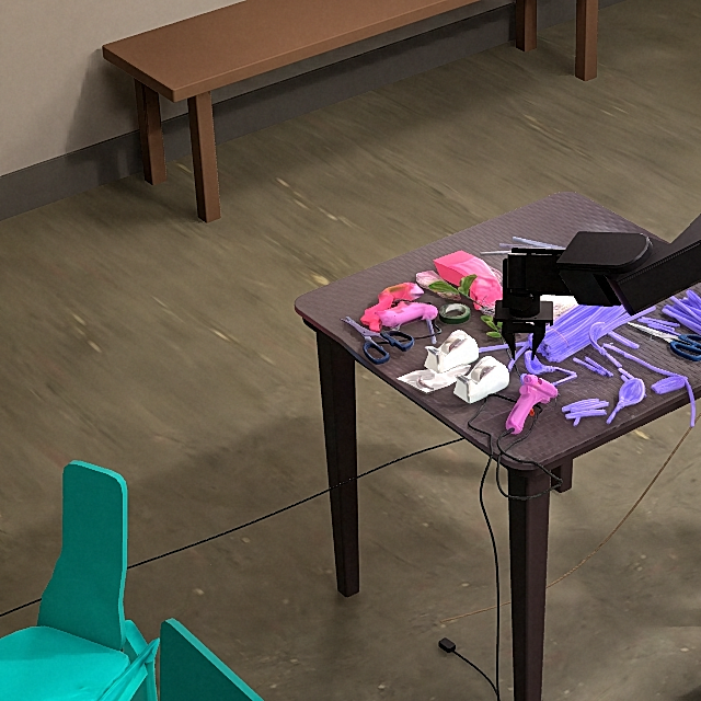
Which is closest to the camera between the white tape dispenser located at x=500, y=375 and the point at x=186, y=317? The white tape dispenser located at x=500, y=375 is closer.
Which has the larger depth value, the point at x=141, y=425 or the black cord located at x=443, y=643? The point at x=141, y=425 is the farther one.
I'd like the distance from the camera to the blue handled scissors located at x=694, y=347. 3.86 m from the camera.
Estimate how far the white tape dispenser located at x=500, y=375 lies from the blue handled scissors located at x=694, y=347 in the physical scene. It's about 0.38 m.
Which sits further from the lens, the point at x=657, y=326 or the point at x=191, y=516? The point at x=191, y=516 is more distant.
